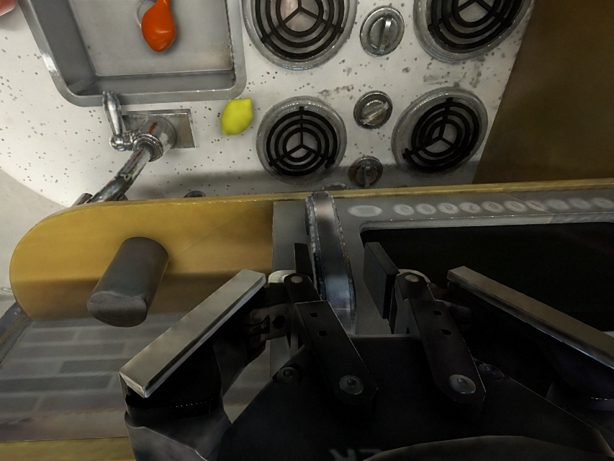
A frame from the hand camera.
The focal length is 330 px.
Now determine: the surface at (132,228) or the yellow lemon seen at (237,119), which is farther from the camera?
the yellow lemon seen at (237,119)
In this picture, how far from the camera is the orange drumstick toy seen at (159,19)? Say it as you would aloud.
four hundred fifteen millimetres
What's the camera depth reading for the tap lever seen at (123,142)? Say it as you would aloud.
four hundred thirteen millimetres
